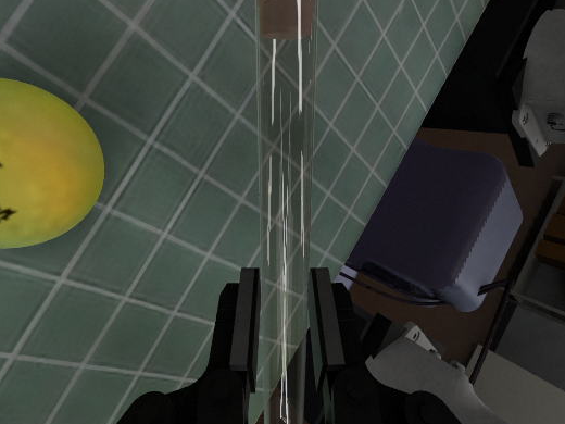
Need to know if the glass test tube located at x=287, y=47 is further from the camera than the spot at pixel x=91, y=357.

No.

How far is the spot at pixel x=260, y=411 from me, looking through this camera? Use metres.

Roughly 0.320 metres.

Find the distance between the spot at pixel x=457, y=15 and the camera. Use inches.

About 13.4 inches.

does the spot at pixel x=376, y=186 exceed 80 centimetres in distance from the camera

No.

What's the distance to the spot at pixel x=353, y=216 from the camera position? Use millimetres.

Its depth is about 326 millimetres.

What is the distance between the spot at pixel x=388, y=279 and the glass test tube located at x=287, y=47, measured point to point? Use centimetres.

roughly 51.4 centimetres

